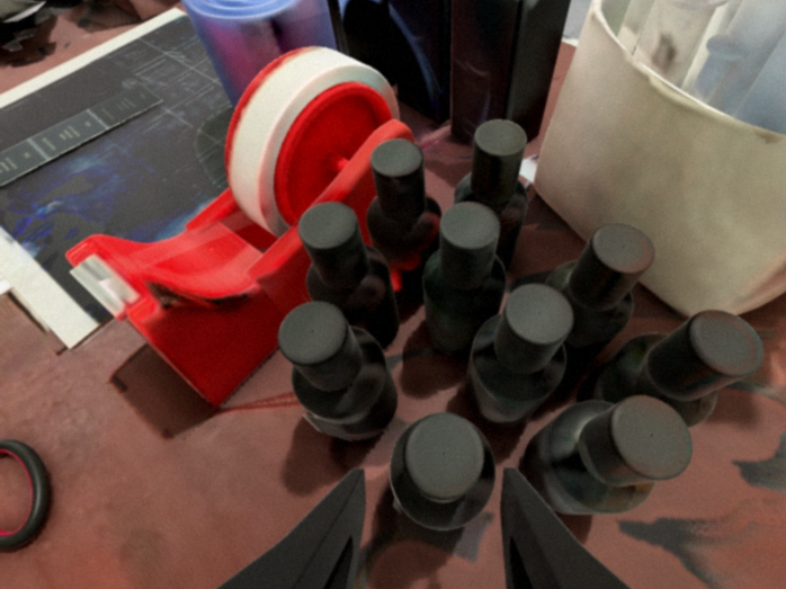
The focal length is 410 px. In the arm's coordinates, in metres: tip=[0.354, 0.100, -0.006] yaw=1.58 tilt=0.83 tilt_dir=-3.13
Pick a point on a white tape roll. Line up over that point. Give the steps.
White tape roll: pixel (277, 137)
Going straight down, the gripper lands at: (433, 491)
Offset right in the picture ~ -0.065 m
Offset up in the picture ~ 0.119 m
Picture right, in the arm's axes = (cos(yaw), sin(yaw)) = (cos(1.58), sin(1.58)) = (-0.009, 1.000)
Picture up, in the arm's axes = (-sin(yaw), cos(yaw)) = (-1.000, -0.009)
Move = offset right * picture right + offset up * picture up = -0.065 * (-0.009, 1.000) + 0.119 * (-1.000, -0.009) = (-0.118, -0.066) m
New position = tip + move = (0.354, 0.100) + (-0.118, -0.066) = (0.236, 0.034) m
Length of the move = sqrt((-0.118)**2 + (-0.066)**2) = 0.135 m
Lined up before the move (within 0.02 m)? 0.135 >= 0.02, so no
